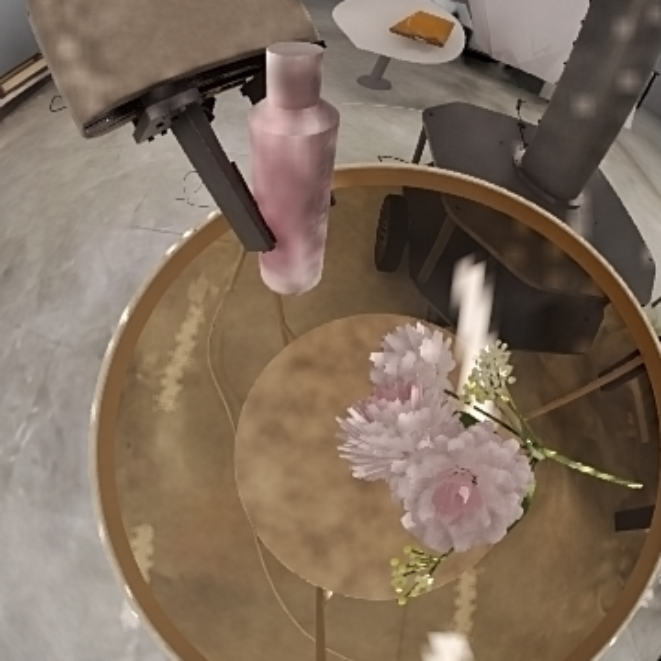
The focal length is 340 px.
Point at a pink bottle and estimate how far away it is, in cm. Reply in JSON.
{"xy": [278, 133], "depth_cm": 12.3}
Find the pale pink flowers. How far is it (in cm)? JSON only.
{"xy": [485, 472], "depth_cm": 13.1}
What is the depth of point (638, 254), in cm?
54.0
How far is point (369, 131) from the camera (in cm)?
132.1
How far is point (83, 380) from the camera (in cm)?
65.5
